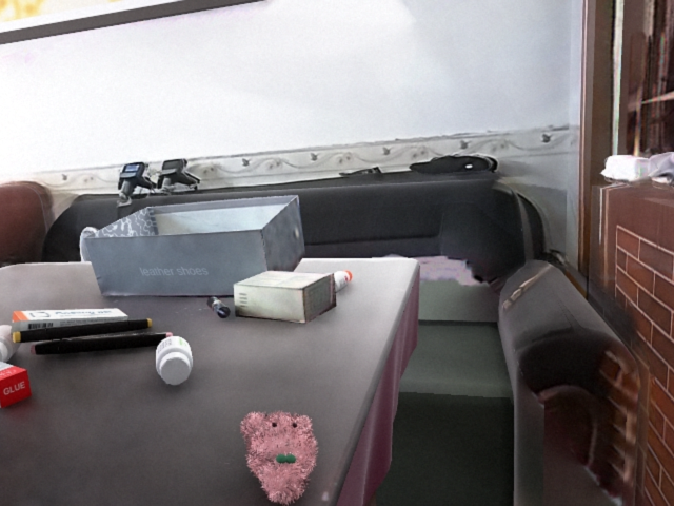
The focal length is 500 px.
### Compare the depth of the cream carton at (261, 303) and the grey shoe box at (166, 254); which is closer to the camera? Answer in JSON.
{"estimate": "cream carton"}

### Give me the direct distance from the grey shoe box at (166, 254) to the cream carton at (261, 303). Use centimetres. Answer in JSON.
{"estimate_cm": 19.9}

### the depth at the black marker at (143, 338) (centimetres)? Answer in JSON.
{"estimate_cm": 54.8}

